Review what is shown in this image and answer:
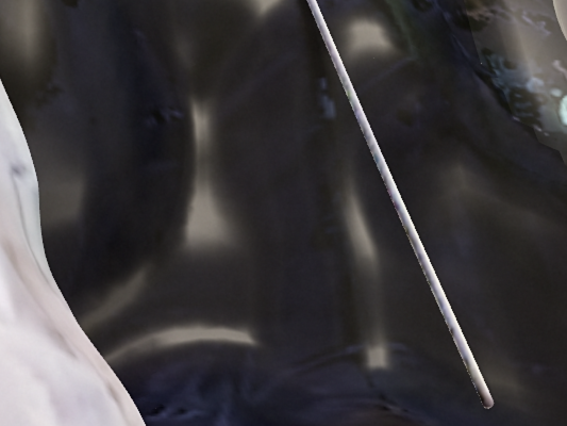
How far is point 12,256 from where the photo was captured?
160 mm

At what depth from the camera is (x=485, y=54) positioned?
0.993 ft

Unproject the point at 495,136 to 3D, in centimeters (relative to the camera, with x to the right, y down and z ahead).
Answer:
(5.3, -1.9, 28.1)

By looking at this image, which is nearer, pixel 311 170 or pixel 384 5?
pixel 311 170

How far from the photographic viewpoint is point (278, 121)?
265mm

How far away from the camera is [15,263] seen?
0.16 m

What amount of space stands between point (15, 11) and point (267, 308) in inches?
3.33

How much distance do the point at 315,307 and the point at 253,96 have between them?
57mm

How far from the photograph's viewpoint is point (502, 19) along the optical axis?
313mm

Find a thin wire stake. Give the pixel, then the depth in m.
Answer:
[380, 159], 0.240 m

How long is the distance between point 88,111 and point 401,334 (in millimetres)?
83

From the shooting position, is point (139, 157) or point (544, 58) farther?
point (544, 58)

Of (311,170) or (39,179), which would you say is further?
(311,170)

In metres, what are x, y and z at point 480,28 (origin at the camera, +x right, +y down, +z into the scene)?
(0.054, -0.050, 0.308)

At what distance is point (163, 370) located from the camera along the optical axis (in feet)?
0.76

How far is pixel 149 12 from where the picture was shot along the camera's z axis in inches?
10.57

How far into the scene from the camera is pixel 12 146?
18.3 centimetres

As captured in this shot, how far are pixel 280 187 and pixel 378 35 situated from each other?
4.7 cm
